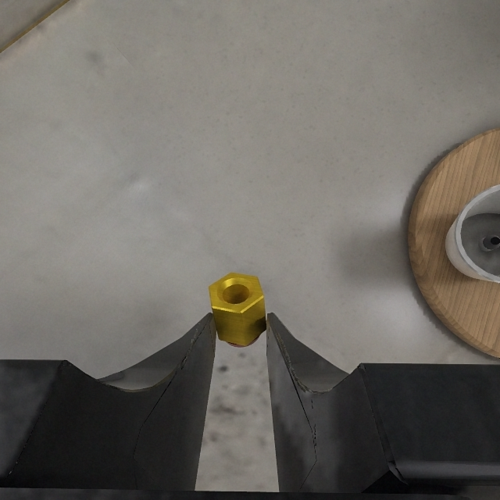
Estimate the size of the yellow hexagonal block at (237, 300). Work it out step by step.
Physical size ≈ 3.2 cm
Edges: (232, 272), (245, 346)
Size in pixels = √((245 - 232)² + (346 - 272)²) = 75 px
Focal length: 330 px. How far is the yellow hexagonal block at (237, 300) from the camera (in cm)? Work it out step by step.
Distance from the camera = focal length · physical size / size in pixels = 330 · 3.2 / 75 = 14.1 cm
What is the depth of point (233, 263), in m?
0.266
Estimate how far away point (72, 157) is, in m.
0.276
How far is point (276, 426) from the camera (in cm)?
10.9
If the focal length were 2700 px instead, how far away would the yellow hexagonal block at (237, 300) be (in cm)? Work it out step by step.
Distance from the camera = focal length · physical size / size in pixels = 2700 · 3.2 / 75 = 115.2 cm
